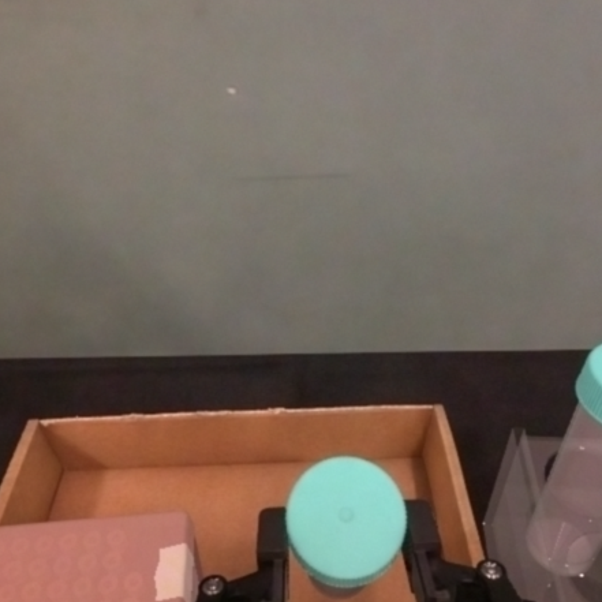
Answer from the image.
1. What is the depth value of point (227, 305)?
About 28.2 inches.
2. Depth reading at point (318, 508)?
About 6.5 inches.
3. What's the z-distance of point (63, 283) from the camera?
About 27.4 inches.
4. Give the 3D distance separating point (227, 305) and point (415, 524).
About 22.4 inches.
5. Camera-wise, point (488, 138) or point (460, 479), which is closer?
Point (460, 479).
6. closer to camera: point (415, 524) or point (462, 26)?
Point (415, 524).
